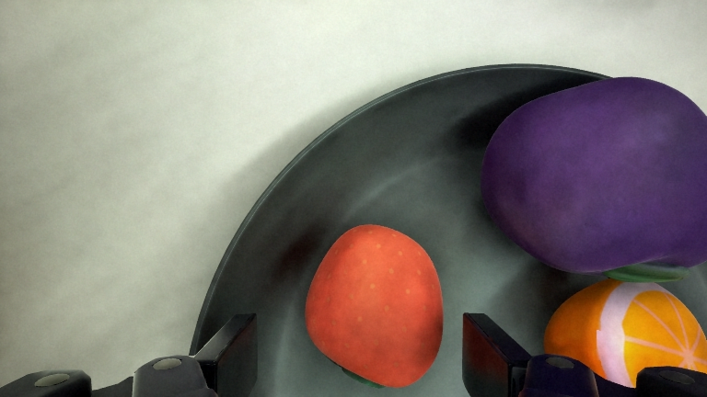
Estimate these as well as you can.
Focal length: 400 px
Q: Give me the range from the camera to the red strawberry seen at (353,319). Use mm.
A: ~120 millimetres
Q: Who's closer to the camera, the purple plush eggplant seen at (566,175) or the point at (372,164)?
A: the purple plush eggplant seen at (566,175)
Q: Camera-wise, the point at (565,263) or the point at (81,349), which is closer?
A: the point at (565,263)
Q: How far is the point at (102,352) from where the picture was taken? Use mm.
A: ~160 millimetres
